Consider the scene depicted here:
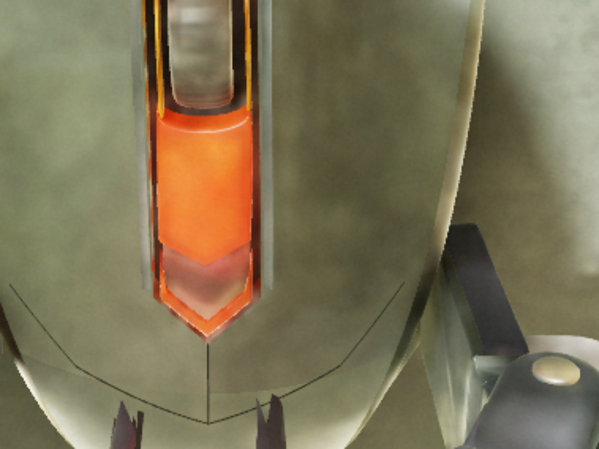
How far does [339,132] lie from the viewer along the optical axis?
0.478 feet

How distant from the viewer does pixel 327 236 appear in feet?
0.492

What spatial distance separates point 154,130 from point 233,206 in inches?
0.51

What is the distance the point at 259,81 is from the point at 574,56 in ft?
0.213

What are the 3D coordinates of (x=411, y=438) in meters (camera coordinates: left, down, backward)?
(-0.022, 0.041, -0.243)

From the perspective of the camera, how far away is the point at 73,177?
0.146 m

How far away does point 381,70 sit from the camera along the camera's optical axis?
0.145 m

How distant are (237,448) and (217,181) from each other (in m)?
0.042

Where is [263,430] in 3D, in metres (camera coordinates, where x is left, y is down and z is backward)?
(0.003, 0.017, -0.104)

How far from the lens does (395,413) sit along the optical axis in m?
0.238

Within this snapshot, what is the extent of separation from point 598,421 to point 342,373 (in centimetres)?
4.0

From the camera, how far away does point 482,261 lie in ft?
0.548

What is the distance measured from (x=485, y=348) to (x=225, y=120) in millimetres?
41

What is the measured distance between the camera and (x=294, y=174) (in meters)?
0.145

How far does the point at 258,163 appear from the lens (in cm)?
14.7

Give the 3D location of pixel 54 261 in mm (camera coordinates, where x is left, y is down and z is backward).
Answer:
(30, 5, -152)

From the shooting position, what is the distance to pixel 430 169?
0.152 metres
